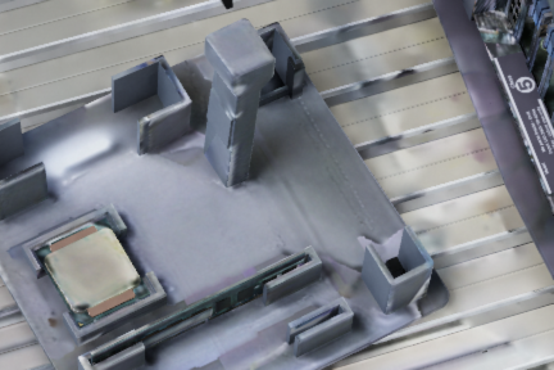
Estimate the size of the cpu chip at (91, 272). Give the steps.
Real size ≈ 4.5 cm
Edges: (58, 292), (126, 252)
Size in pixels = √((126 - 58)² + (292 - 252)²) = 79 px
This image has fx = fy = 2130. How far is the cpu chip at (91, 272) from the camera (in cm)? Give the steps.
Distance = focal length × real size / size in pixels = 2130 × 4.5 / 79 = 121.3 cm
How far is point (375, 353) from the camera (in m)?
1.20
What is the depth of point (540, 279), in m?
1.22
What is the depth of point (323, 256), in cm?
121.3
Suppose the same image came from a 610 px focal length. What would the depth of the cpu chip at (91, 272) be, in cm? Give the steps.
Distance = focal length × real size / size in pixels = 610 × 4.5 / 79 = 34.7 cm
